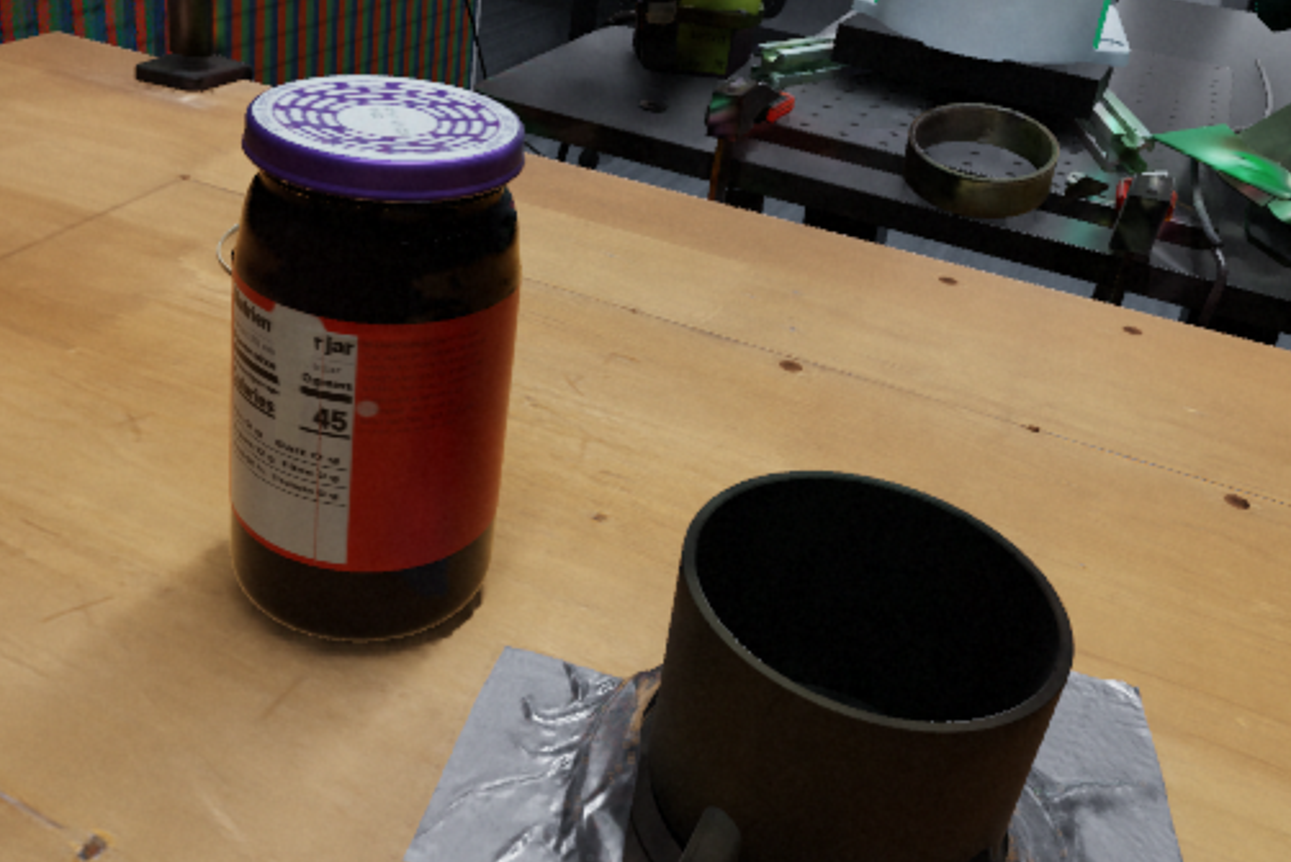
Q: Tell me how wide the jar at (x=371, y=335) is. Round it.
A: Maybe 7 cm.
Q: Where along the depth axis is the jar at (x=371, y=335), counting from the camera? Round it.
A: Close to 28 cm.
